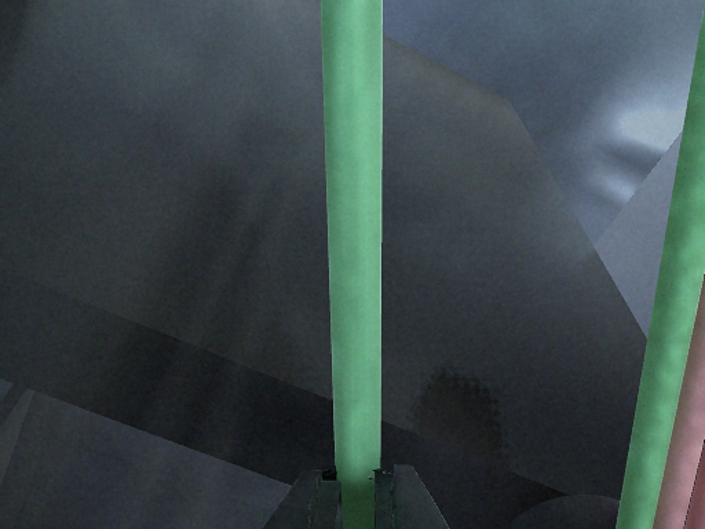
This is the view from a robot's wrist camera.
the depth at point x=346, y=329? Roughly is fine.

Approximately 8 cm.

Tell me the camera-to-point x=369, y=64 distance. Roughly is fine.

Its depth is about 7 cm.

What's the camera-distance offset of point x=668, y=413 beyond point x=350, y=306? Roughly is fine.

by 3 cm

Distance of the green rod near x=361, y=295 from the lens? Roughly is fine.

It's 8 cm away.

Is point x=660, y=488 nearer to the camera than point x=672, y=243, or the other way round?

Point x=672, y=243 is closer.

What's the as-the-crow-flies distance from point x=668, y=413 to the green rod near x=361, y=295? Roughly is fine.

Close to 6 cm.

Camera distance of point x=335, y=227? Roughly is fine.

Close to 8 cm.

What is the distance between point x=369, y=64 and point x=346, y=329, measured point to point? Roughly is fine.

Roughly 3 cm in a straight line.

